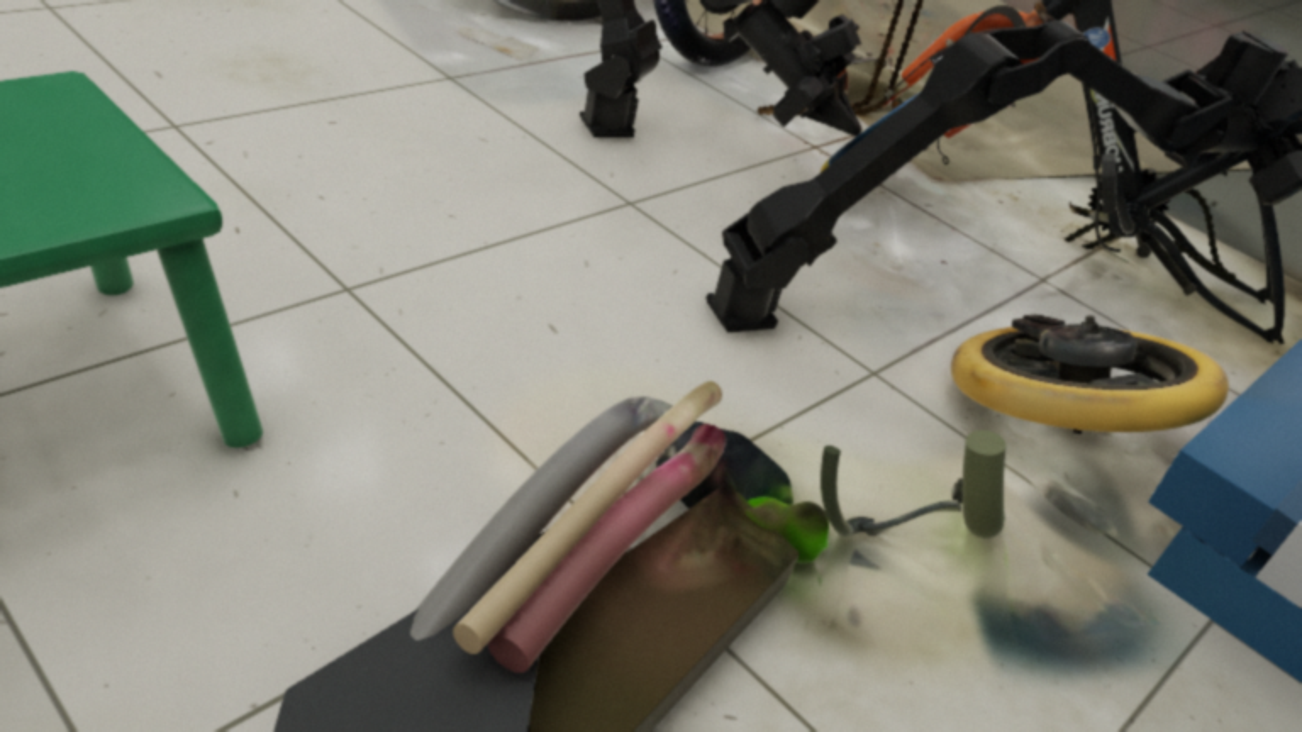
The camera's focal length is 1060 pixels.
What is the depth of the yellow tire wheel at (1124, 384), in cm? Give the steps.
True span ≈ 26.0 cm
Edges: (961, 342), (1218, 409)
Span in pixels = √((1218 - 961)² + (409 - 342)²) = 266 px
Distance from the camera = focal length · true span / span in pixels = 1060 · 26.0 / 266 = 103.6 cm
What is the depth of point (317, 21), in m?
1.642
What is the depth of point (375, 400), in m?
0.985
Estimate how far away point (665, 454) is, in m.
0.987
